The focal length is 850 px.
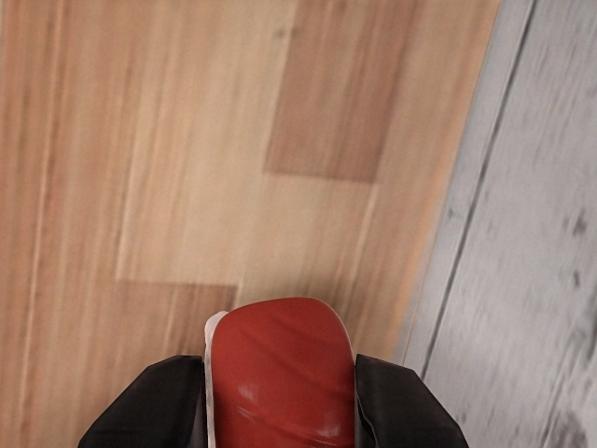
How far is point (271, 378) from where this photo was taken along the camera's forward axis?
0.16m

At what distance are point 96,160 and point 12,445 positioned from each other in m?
0.08

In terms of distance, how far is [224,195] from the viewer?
20.3cm

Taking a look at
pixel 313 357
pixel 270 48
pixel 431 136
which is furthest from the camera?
pixel 431 136

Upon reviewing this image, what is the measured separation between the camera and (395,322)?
233 millimetres

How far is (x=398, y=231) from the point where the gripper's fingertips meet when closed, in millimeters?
62

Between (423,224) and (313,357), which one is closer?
(313,357)

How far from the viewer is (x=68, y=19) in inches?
6.93

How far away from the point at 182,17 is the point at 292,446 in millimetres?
92

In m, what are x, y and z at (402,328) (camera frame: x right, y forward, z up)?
(0.029, 0.234, -0.029)

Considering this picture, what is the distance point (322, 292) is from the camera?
0.730ft

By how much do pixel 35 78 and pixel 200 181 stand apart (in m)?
0.04

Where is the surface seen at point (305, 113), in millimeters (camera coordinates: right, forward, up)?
(2, 199, 26)

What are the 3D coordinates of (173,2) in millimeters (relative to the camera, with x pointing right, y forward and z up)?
(-26, 180, 47)

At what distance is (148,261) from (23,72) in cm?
5.3

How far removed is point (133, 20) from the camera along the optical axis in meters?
0.18

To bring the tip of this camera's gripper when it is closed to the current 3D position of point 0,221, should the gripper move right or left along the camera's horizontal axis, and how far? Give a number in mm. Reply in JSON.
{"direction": "left", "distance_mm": 63}

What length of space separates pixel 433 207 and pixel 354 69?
0.04 m

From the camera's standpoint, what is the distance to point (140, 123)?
190mm

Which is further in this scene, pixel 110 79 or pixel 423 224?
pixel 423 224

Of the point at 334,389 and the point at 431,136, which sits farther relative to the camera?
the point at 431,136

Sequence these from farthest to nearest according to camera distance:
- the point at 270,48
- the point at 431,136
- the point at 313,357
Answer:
the point at 431,136, the point at 270,48, the point at 313,357

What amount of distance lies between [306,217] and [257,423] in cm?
6.3

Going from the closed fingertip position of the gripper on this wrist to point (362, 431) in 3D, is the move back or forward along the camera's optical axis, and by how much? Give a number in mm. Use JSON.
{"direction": "back", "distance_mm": 34}

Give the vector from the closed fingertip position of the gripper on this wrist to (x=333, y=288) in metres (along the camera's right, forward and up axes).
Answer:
(0.013, 0.043, 0.021)

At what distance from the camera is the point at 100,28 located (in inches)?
7.03

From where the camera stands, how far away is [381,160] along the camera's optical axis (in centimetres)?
21.0
